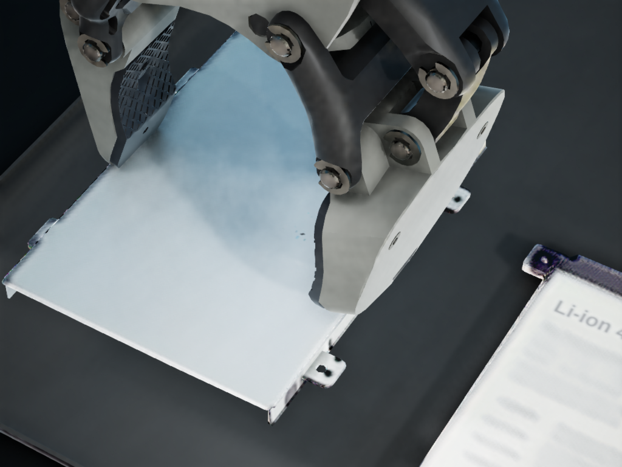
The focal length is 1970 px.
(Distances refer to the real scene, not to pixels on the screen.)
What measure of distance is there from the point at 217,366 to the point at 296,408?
0.181ft

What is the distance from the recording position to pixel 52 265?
1.496ft

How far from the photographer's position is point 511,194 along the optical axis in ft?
1.760

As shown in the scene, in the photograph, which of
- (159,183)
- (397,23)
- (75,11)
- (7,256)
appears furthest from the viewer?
(7,256)

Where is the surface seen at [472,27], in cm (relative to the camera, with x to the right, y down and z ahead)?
(3.3, -4.2, 39.8)

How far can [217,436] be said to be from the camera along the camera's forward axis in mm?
480

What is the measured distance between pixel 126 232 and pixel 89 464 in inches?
2.22

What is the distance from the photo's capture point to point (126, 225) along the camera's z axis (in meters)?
0.465

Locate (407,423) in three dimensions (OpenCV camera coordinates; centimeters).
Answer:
(2.4, 4.7, 48.3)

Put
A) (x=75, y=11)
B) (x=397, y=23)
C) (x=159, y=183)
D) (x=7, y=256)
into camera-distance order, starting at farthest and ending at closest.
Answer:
(x=7, y=256) > (x=159, y=183) > (x=75, y=11) > (x=397, y=23)

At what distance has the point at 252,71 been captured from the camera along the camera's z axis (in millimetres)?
502

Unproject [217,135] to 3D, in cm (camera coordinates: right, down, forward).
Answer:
(-2.3, -2.4, 48.6)

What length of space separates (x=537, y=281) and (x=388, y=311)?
1.60 inches

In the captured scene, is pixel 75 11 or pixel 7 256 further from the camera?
pixel 7 256

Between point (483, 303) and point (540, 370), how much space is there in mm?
31

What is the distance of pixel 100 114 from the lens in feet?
1.520

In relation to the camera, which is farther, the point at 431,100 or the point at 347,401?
the point at 347,401

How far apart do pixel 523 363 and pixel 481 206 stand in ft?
0.199

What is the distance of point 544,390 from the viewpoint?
48.2 centimetres

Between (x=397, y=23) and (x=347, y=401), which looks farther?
(x=347, y=401)

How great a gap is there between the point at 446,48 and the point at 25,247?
0.174 meters

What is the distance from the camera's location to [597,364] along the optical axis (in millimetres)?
488

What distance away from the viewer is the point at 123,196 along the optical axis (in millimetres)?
471
